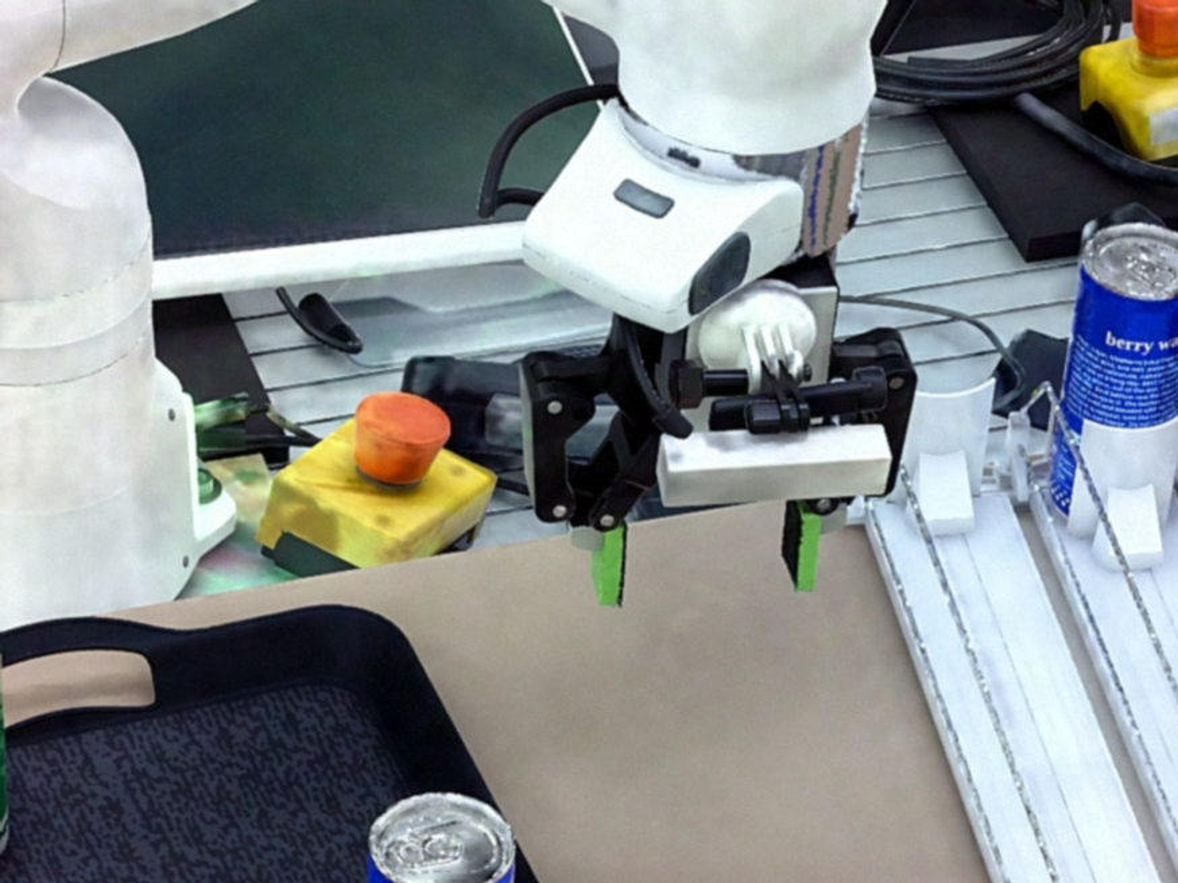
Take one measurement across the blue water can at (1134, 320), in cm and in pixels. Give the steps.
True size ~ 8.8 cm
Edges: (1118, 427), (1149, 223)
Size in pixels = sqrt((1149 - 1118)**2 + (427 - 223)**2) = 206 px
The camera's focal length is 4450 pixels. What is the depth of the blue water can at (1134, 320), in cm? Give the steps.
Depth = focal length * true size / size in pixels = 4450 * 8.8 / 206 = 190.1 cm
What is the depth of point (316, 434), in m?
2.196
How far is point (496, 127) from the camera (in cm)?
232.7
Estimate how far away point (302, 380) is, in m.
2.228
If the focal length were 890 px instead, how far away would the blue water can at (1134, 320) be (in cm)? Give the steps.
Depth = focal length * true size / size in pixels = 890 * 8.8 / 206 = 38.0 cm
